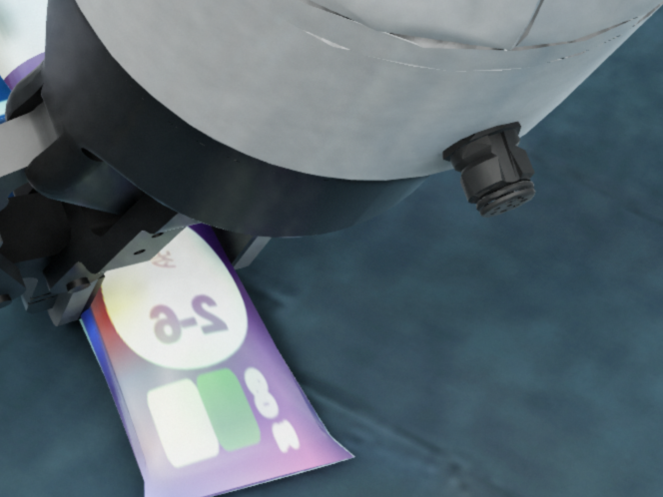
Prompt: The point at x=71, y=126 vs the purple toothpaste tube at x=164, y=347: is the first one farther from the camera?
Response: no

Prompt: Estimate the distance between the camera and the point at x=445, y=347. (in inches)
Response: 16.4 inches

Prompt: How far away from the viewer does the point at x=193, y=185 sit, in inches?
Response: 10.7 inches

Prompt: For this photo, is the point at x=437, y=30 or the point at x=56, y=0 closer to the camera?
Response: the point at x=437, y=30

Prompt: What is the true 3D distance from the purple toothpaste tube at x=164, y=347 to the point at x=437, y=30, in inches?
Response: 8.0 inches

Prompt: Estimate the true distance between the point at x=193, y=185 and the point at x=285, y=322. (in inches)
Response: 5.9 inches

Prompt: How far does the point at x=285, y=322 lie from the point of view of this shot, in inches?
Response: 16.5 inches

